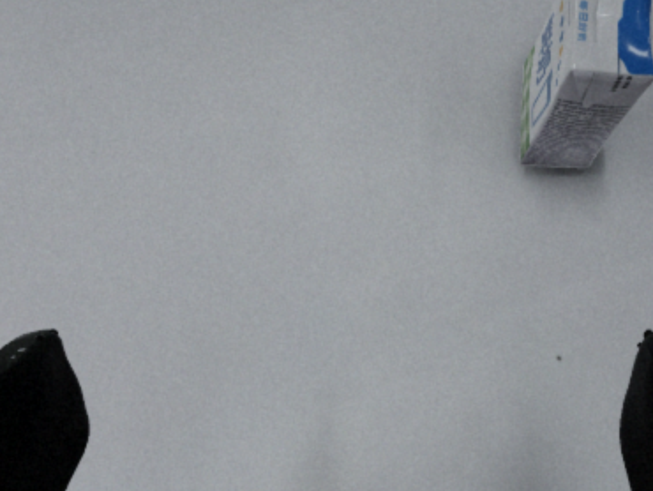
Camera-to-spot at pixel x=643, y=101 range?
13.7 inches
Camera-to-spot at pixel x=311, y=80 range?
14.8 inches
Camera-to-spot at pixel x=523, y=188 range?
13.6 inches
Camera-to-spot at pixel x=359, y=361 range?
13.0 inches
